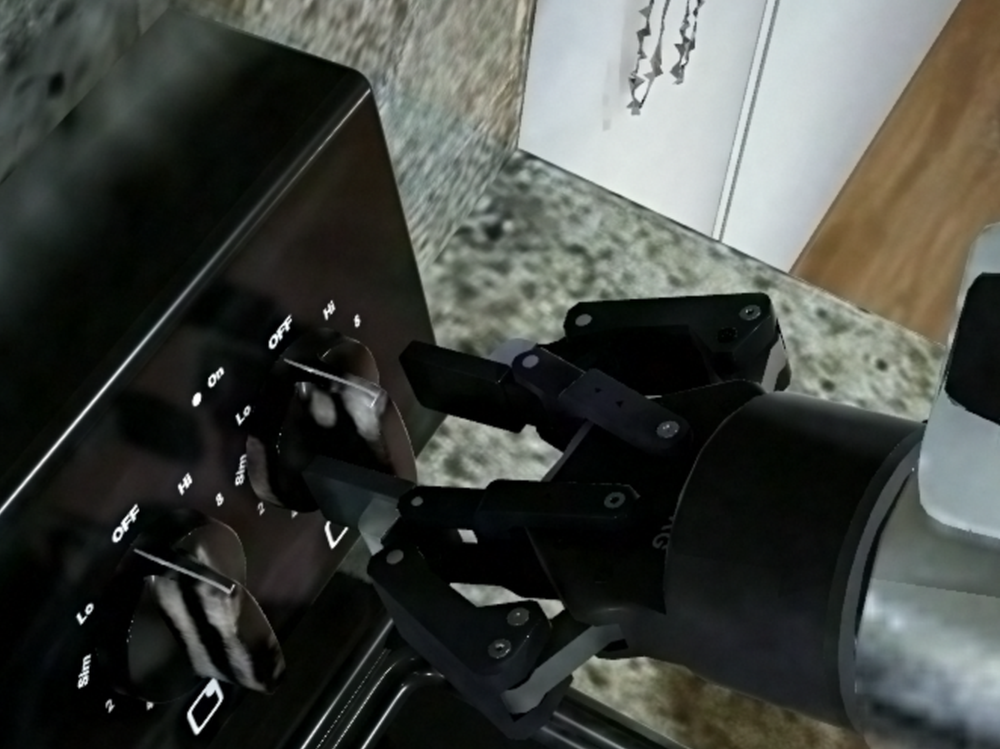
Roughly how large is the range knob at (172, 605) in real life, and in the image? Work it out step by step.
Real span ≈ 4.0 cm
Endpoints: (100, 612), (253, 599)
Apparent span = √((253 - 100)² + (612 - 599)²) = 154 px
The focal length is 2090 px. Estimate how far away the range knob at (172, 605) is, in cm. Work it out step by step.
Distance from the camera = focal length · real span / apparent span = 2090 · 4.0 / 154 = 54.3 cm
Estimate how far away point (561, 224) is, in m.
1.008
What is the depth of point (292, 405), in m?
0.576
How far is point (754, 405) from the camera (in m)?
0.498
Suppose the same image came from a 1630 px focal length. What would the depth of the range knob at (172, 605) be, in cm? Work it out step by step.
Distance from the camera = focal length · real span / apparent span = 1630 · 4.0 / 154 = 42.3 cm
